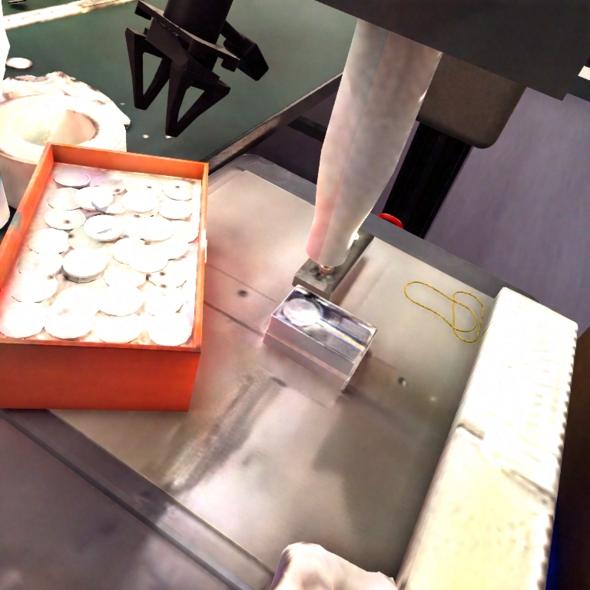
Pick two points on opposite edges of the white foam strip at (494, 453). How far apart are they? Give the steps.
True span ≈ 7.6 cm
Edge pixels: (447, 437), (559, 476)
Span in the image = √((559 - 447)² + (476 - 437)²) = 119 px
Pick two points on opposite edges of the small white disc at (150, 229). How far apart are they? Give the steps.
True span ≈ 2.6 cm
Edge pixels: (136, 229), (174, 229)
Span in the image = 174 - 136 = 38 px
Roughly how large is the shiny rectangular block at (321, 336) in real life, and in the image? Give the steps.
True span ≈ 7.3 cm
Edge pixels: (275, 309), (361, 360)
Span in the image = √((361 - 275)² + (360 - 309)²) = 100 px
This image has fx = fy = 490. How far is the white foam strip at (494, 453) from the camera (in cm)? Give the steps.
Depth = focal length × true span / span in the image = 490 × 7.6 / 119 = 31.3 cm
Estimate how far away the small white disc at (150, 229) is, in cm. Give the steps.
Depth = focal length × true span / span in the image = 490 × 2.6 / 38 = 33.5 cm
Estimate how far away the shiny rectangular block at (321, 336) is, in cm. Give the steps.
Depth = focal length × true span / span in the image = 490 × 7.3 / 100 = 35.8 cm
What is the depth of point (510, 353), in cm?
40.0
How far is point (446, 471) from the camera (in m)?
0.31
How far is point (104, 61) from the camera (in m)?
0.71
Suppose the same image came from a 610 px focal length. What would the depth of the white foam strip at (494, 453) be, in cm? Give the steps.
Depth = focal length × true span / span in the image = 610 × 7.6 / 119 = 39.0 cm
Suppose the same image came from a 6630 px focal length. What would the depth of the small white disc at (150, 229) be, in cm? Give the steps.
Depth = focal length × true span / span in the image = 6630 × 2.6 / 38 = 453.6 cm
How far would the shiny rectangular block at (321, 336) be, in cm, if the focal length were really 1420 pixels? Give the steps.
Depth = focal length × true span / span in the image = 1420 × 7.3 / 100 = 103.7 cm
